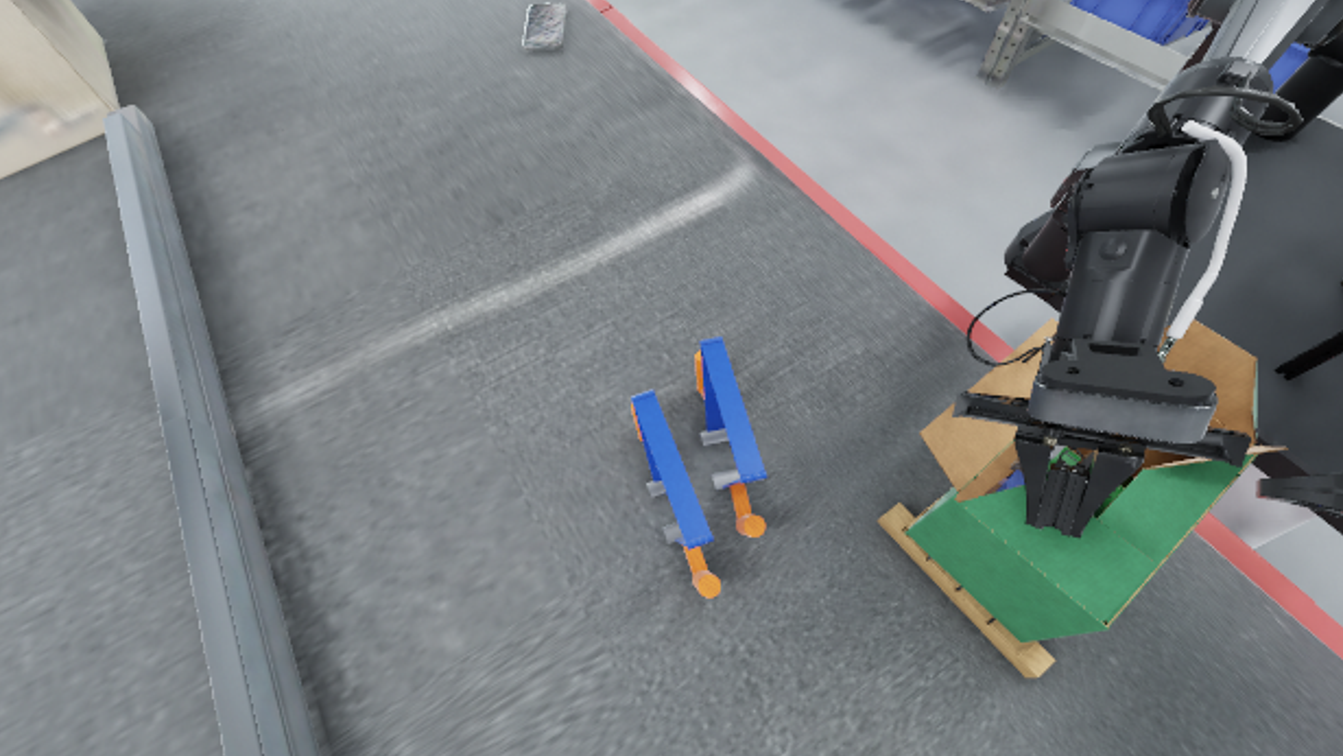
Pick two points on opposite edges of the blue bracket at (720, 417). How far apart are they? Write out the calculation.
Real size: about 20.4 cm
Endpoints: (700, 352), (757, 537)
Apparent size = sqrt((757 - 700)^2 + (537 - 352)^2) = 194 px
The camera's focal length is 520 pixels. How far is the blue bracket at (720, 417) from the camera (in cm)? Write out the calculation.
Depth = focal length * real size / apparent size = 520 * 20.4 / 194 = 54.7 cm
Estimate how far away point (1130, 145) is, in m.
0.33
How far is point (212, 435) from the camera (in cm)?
62.4
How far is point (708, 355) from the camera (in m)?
0.54
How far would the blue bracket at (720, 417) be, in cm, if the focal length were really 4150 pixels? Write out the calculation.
Depth = focal length * real size / apparent size = 4150 * 20.4 / 194 = 436.4 cm
